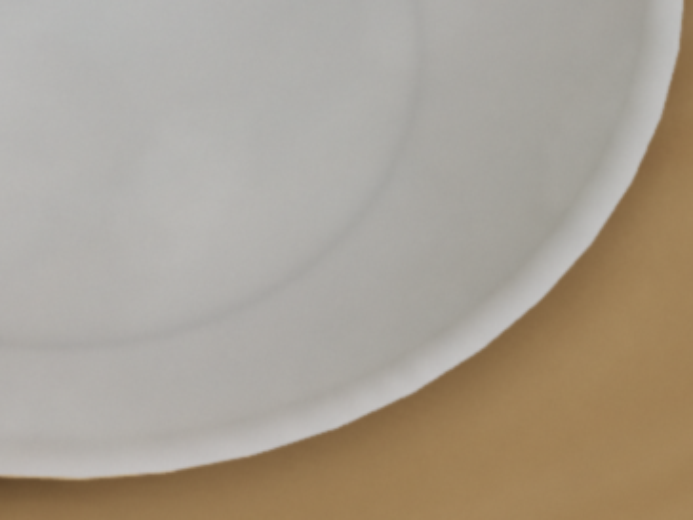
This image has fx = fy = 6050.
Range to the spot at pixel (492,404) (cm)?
It's about 46.4 cm away.

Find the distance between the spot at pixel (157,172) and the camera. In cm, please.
Roughly 46.8 cm.

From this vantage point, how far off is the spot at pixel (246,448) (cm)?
Roughly 44.0 cm from the viewpoint.

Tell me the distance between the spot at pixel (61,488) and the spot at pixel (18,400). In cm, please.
About 1.3 cm apart.

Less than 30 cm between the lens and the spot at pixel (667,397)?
No

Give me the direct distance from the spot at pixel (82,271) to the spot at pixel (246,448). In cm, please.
It comes to 2.9 cm.

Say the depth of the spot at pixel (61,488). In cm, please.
Looks like 45.7 cm.

